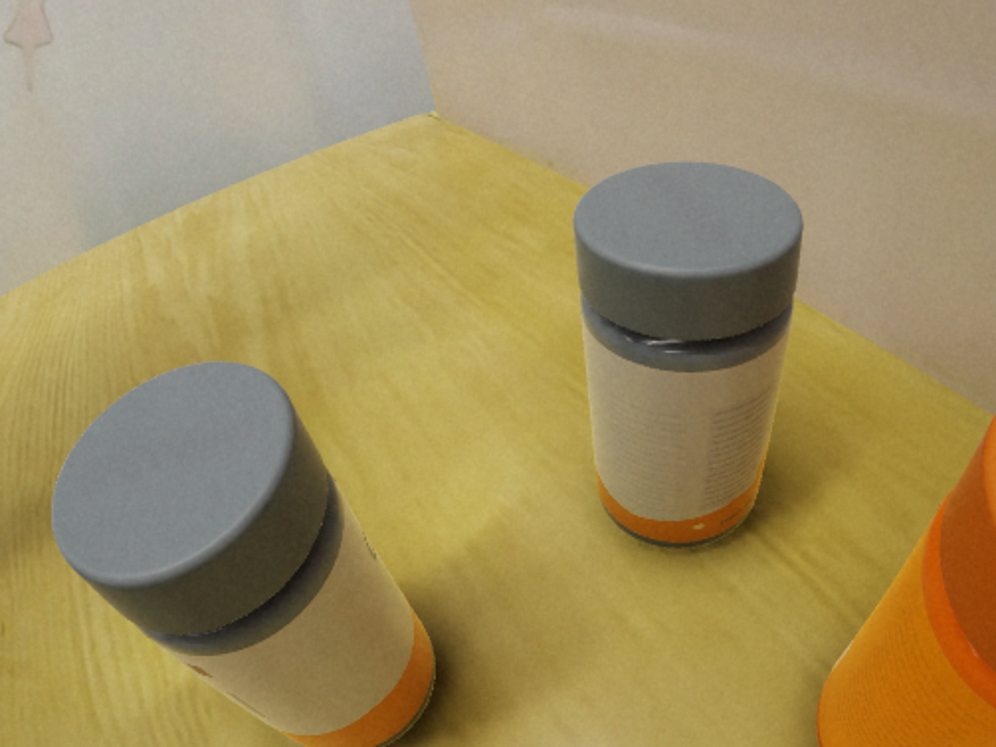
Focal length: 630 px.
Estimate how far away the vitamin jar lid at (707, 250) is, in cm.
12.7
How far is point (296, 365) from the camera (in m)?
0.258
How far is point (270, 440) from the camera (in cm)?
9.0
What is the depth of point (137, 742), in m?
0.122
